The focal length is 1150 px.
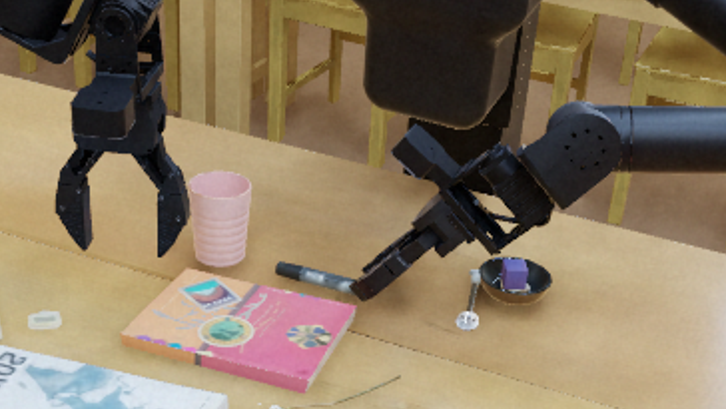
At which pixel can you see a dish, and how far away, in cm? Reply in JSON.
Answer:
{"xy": [489, 270], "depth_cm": 147.9}

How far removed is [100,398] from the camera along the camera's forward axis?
3.860 feet

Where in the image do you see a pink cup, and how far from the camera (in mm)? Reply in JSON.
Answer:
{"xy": [224, 232], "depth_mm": 1453}

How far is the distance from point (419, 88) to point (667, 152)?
0.413m

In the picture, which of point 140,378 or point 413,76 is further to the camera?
point 413,76

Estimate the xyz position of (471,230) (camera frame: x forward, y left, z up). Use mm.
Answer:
(1306, -124, -29)

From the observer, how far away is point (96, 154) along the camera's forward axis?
46.02 inches

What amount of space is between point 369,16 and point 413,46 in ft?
0.229

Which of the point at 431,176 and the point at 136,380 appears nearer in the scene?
the point at 136,380

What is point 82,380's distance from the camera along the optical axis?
3.940 ft

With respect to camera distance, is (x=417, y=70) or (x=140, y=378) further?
(x=417, y=70)

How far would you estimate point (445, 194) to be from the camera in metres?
1.299

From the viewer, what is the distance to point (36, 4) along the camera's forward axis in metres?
1.091

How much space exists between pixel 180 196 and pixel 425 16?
0.450m

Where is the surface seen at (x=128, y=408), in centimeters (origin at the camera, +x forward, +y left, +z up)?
(116.5, 23.5, -20.5)

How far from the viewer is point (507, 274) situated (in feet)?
4.716

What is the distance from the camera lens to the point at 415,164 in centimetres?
129.3

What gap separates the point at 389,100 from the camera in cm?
156.3

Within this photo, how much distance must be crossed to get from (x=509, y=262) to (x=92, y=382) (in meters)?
0.541
